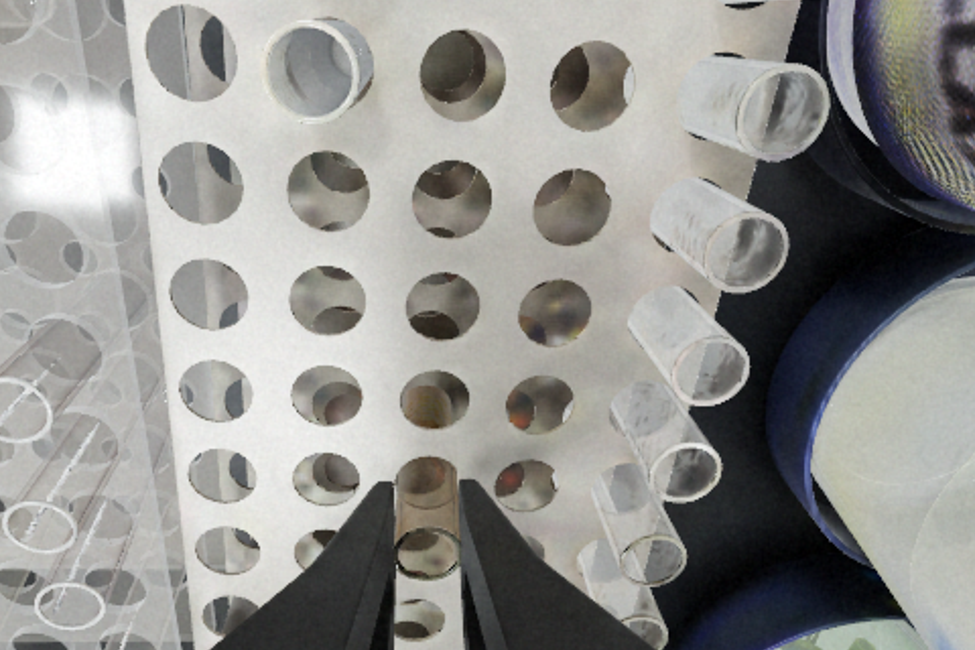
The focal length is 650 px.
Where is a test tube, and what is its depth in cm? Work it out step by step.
Pixel: (419, 559)
Endpoints: (427, 457), (427, 580)
Span in pixels = 580 - 457 = 123 px
Real span ≈ 2.2 cm
Distance = focal length × real span / span in pixels = 650 × 2.2 / 123 = 11.6 cm
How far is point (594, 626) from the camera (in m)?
0.063
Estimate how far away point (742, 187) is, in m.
0.104
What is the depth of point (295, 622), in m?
0.065
